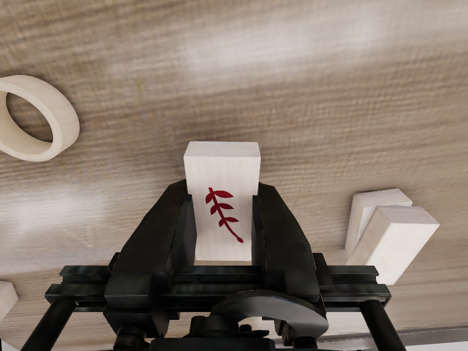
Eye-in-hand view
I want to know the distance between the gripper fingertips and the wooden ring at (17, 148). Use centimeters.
The wooden ring is located 11.4cm from the end effector's fingertips.
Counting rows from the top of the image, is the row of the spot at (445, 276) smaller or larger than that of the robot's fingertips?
The row number is larger for the spot at (445, 276).
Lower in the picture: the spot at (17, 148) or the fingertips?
The fingertips are lower in the picture.
